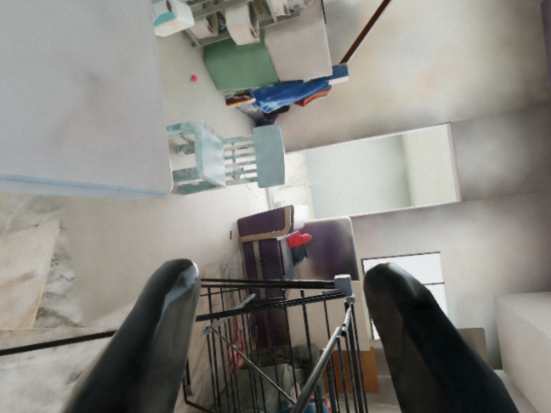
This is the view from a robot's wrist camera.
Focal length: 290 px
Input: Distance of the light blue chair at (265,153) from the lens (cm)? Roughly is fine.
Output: 164 cm
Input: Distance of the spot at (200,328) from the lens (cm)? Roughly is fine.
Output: 172 cm
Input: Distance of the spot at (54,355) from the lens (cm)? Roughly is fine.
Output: 93 cm
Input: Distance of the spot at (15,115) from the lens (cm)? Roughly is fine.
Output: 23 cm
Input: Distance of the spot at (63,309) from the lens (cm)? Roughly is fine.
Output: 98 cm
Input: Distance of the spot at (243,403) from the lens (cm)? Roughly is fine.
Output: 156 cm
